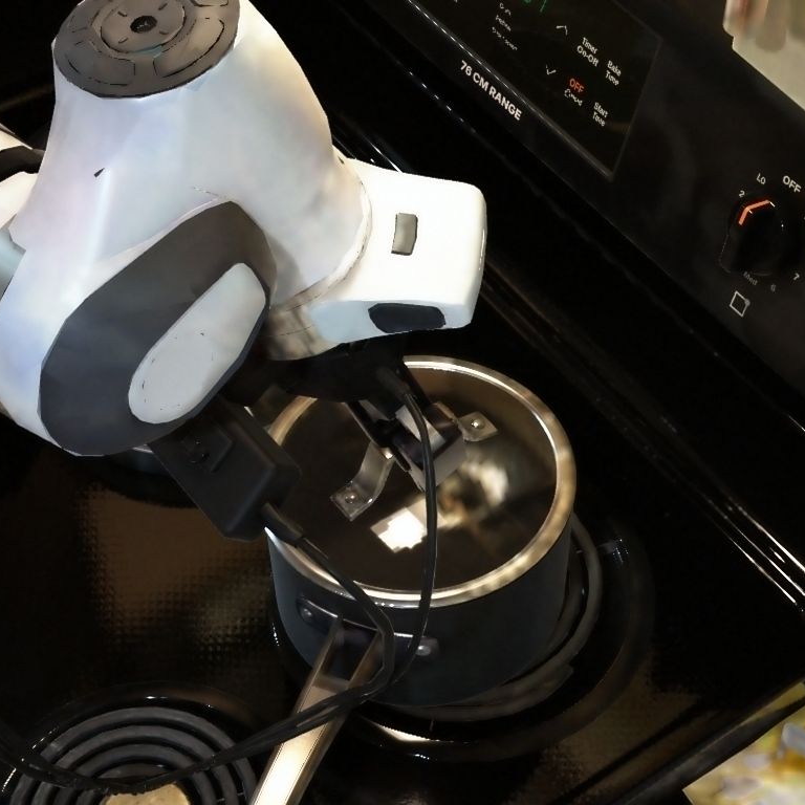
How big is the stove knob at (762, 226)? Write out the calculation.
Real size: about 4.7 cm
Endpoints: (753, 273), (770, 190)
Size in pixels = sqrt((770 - 753)^2 + (273 - 190)^2) = 85 px
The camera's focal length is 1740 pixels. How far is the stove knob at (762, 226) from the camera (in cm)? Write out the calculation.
Distance = focal length * real size / size in pixels = 1740 * 4.7 / 85 = 96.2 cm
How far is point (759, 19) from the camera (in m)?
0.501
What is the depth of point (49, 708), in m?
1.002
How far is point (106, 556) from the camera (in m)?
1.073
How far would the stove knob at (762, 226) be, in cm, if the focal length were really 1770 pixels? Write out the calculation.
Distance = focal length * real size / size in pixels = 1770 * 4.7 / 85 = 97.9 cm
